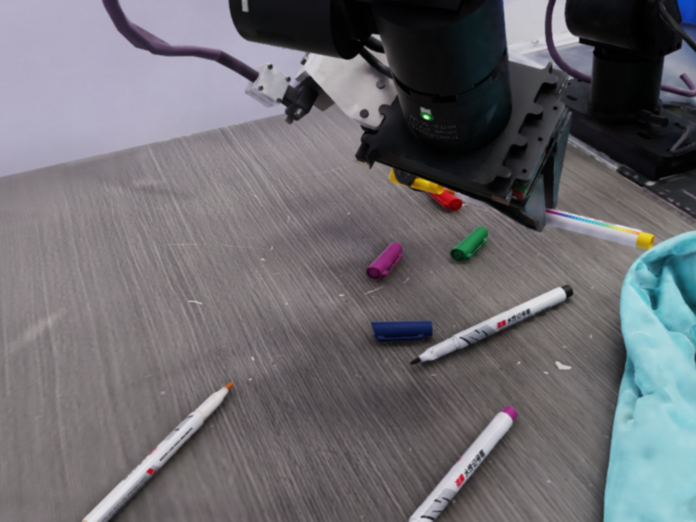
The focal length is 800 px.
[INFO] estimated depth of the blue pen cap located at column 424, row 329: 0.542 metres
[INFO] farther from lens, the surface at column 560, row 364 or the purple pen cap located at column 385, row 263: the purple pen cap located at column 385, row 263
[INFO] depth to the green pen cap located at column 480, row 236: 0.636 metres
[INFO] proximity winner the surface at column 288, row 316 vs the surface at column 592, row 11: the surface at column 288, row 316
[INFO] the white pen located at column 539, row 304 to the blue pen cap located at column 424, row 329 dist: 0.083 metres
[INFO] distant one of the surface at column 481, row 42, the white pen located at column 539, row 304: the white pen located at column 539, row 304
[INFO] depth at the surface at column 523, row 393: 0.495 metres
[INFO] the surface at column 152, row 77/the surface at column 12, row 463 farther from lens: the surface at column 152, row 77
